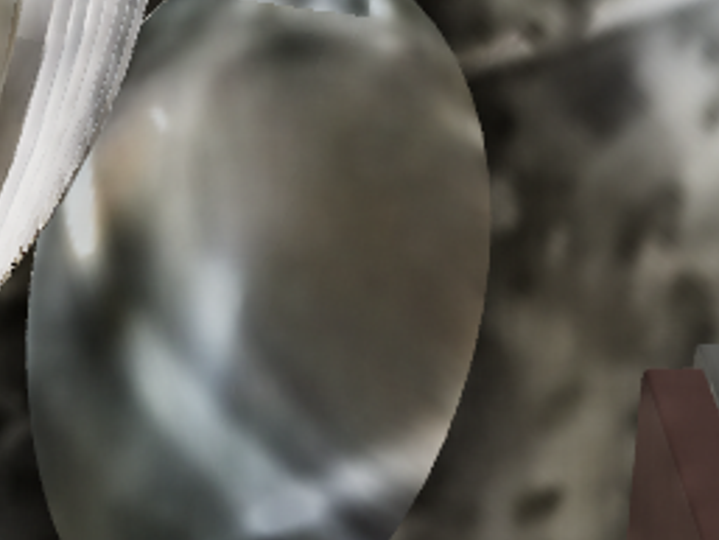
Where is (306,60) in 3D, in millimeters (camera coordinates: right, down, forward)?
(-3, -13, 124)

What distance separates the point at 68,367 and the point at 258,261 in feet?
0.046

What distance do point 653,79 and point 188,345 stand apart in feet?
0.110

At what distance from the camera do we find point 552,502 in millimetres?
134

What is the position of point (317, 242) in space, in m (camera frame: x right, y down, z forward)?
(-0.003, -0.002, 0.129)

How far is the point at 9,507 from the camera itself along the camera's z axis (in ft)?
0.435

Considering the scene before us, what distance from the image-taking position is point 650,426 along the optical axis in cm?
10.6

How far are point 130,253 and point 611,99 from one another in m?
0.031

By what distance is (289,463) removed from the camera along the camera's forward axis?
0.131 m

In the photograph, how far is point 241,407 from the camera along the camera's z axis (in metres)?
0.131

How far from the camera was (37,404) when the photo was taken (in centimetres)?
12.3

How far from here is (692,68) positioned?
129mm

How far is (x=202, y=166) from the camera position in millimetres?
126
